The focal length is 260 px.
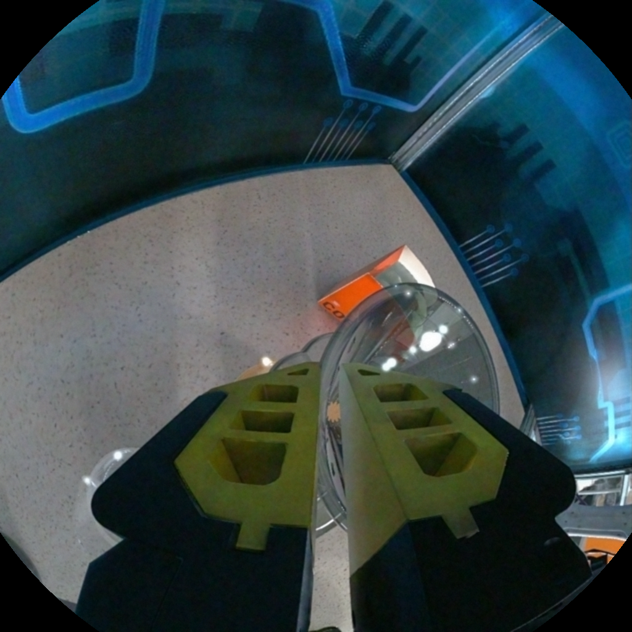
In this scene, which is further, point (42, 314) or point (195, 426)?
point (42, 314)

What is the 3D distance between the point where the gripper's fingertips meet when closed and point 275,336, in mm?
204

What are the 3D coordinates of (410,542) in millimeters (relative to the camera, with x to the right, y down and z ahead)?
(9, 22, 18)

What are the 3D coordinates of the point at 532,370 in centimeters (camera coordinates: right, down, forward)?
(55.0, 13.7, 50.3)

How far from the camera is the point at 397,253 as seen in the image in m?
0.215

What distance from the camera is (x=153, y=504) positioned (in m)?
0.020

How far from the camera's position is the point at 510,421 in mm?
454

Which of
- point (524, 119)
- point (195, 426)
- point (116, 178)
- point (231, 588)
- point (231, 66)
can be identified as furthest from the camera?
point (524, 119)

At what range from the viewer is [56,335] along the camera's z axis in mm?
174

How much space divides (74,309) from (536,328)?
0.810 meters

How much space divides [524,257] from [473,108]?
0.337 metres

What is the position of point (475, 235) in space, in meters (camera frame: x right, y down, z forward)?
(0.362, -0.183, 0.505)

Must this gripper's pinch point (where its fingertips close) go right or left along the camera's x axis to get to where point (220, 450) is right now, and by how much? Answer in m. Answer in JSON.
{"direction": "left", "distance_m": 0.019}

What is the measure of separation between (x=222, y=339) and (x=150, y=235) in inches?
5.87

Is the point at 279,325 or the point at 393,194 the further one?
the point at 393,194

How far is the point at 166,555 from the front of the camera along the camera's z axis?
1.4 centimetres

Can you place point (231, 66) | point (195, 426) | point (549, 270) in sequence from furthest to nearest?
point (549, 270) → point (231, 66) → point (195, 426)

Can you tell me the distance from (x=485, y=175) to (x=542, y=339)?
0.394 meters

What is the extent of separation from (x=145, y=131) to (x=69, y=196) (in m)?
0.108

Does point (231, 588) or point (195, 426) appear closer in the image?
point (231, 588)

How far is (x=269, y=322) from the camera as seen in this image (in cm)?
28.5

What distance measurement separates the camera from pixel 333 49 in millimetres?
190

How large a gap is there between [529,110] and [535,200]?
0.187 meters

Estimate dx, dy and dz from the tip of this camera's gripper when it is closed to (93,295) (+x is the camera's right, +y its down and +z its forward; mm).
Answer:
(-234, -41, 119)

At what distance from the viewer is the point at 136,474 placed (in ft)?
0.077

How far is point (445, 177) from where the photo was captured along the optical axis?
49.1 cm

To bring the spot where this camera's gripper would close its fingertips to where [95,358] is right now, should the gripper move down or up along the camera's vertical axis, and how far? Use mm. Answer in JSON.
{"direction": "down", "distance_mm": 21}
